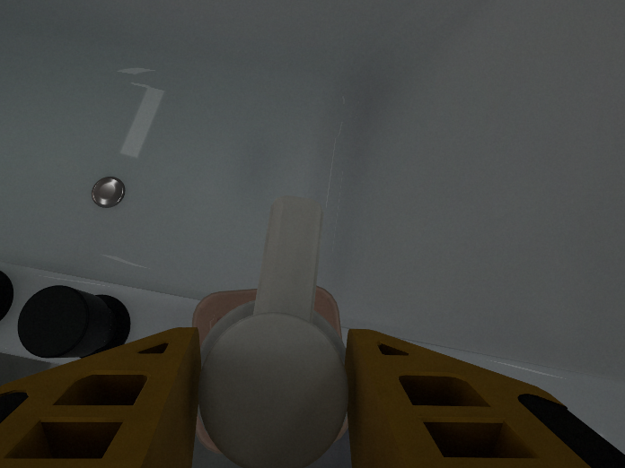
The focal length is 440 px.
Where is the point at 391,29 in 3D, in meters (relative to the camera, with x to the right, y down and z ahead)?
(0.144, -0.381, 0.809)

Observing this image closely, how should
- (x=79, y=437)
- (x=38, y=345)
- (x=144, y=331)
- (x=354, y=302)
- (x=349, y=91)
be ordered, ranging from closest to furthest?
1. (x=79, y=437)
2. (x=38, y=345)
3. (x=144, y=331)
4. (x=354, y=302)
5. (x=349, y=91)

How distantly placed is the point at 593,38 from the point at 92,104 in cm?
89.1

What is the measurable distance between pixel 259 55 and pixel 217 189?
294 millimetres

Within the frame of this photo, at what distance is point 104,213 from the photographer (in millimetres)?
852

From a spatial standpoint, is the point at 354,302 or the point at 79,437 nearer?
the point at 79,437

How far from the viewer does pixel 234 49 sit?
34.82 inches

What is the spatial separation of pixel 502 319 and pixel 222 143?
62.8cm

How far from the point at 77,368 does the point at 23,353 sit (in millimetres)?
338

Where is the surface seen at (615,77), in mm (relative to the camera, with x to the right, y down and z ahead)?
(318, -167, 487)

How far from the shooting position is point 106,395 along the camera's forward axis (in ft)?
0.231

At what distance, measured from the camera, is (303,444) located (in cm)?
8.1

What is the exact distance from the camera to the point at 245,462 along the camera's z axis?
79 millimetres

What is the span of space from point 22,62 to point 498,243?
102.6 centimetres

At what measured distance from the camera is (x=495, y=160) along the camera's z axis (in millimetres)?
594

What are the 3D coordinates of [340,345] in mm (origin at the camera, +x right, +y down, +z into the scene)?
(7, 29, 121)

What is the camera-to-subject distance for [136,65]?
3.039 feet

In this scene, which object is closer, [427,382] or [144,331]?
[427,382]

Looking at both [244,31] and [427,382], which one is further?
[244,31]

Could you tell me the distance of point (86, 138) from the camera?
2.912ft

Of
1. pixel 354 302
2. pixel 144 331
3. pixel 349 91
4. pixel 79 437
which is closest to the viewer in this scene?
pixel 79 437

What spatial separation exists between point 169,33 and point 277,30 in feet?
0.753

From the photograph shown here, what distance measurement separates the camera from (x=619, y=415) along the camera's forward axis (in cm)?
37.1
